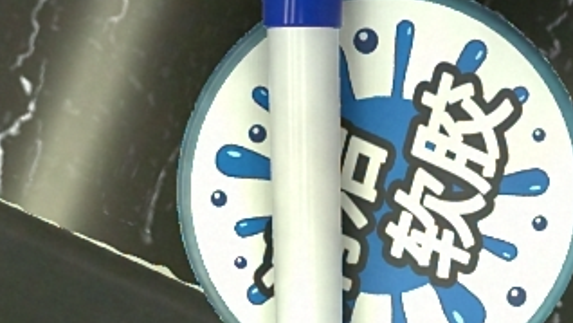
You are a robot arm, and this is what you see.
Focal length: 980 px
For this image, determine the depth of the surface at <280, 278>. Report lengths in cm. Answer in JSON. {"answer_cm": 13.7}
Under 48 cm from the camera, the surface at <24, 257>? Answer in JSON. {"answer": true}
Compute the depth of the surface at <101, 73> in camera coordinates. Report lengths in cm. Answer in JSON. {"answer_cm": 22.1}
